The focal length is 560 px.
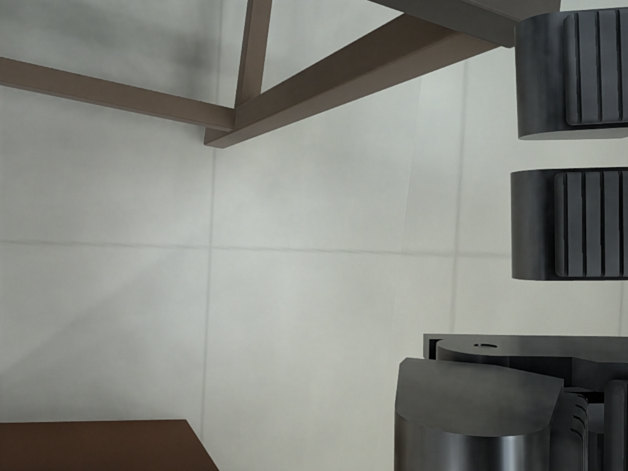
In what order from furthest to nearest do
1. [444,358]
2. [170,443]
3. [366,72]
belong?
[170,443]
[366,72]
[444,358]

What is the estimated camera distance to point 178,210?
1.073 metres

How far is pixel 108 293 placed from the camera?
102.6cm

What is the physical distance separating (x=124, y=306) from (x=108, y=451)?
256 mm

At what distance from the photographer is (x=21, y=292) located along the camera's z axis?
0.966m

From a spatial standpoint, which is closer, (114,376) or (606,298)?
(114,376)

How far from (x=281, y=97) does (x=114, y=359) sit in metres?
0.603

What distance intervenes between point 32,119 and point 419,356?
94.3 cm

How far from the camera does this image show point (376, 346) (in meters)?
1.272

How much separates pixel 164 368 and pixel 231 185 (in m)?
0.374

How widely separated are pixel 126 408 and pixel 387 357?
0.571 meters

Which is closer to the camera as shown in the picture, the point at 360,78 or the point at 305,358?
the point at 360,78

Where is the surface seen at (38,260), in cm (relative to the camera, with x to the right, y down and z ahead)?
(-47.5, 4.4, 97.6)

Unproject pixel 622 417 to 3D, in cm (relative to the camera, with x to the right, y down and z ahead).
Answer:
(3.4, 2.0, 6.2)

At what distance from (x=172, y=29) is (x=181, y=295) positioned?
500 mm

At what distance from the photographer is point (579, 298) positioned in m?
1.539

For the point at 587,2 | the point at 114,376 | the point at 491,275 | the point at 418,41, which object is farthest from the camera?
the point at 587,2

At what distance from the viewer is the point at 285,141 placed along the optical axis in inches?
45.66

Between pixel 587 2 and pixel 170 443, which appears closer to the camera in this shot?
pixel 170 443

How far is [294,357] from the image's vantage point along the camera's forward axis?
118.7cm

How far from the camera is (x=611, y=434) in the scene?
0.063 m

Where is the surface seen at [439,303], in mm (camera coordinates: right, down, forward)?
(298, 162, 1341)

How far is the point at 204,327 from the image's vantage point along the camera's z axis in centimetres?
110.3
